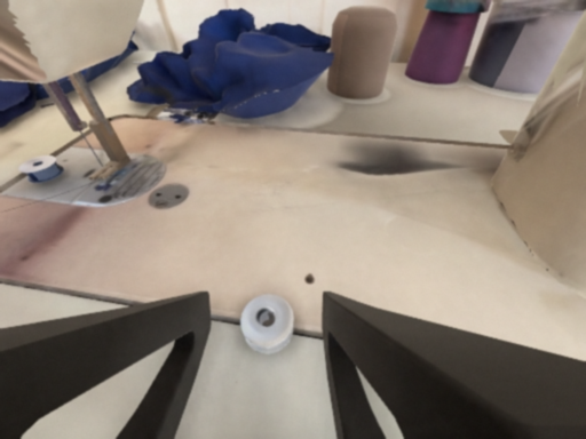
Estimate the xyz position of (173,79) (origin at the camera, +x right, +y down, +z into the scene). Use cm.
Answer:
(-13.2, -15.4, 27.7)

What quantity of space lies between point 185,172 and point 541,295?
22.0 cm

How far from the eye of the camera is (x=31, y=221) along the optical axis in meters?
0.151

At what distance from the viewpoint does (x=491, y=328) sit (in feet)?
0.353

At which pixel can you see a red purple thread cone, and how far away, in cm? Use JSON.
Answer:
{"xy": [448, 60], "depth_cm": 29.6}

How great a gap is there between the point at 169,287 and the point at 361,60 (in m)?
0.262

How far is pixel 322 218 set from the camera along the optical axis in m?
0.153

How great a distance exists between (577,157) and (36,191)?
0.301 metres

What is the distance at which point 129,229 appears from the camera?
0.480ft

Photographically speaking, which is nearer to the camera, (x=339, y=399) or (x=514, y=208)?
(x=339, y=399)

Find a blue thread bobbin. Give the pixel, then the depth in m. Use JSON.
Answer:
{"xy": [44, 168], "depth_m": 0.170}

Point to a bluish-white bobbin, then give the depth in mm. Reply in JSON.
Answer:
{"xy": [283, 326], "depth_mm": 97}

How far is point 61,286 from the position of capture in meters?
0.121

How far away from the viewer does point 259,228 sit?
14.7 centimetres

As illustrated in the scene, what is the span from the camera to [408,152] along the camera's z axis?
0.206 meters

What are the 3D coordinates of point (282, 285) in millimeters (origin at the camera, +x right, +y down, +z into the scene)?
(-5, 32, 122)

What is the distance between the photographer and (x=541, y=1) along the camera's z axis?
0.240m

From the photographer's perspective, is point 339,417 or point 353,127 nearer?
point 339,417

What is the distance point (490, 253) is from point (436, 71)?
26.9cm

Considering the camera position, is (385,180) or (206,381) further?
(385,180)

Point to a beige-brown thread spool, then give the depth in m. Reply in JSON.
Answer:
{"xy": [356, 64], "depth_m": 0.252}
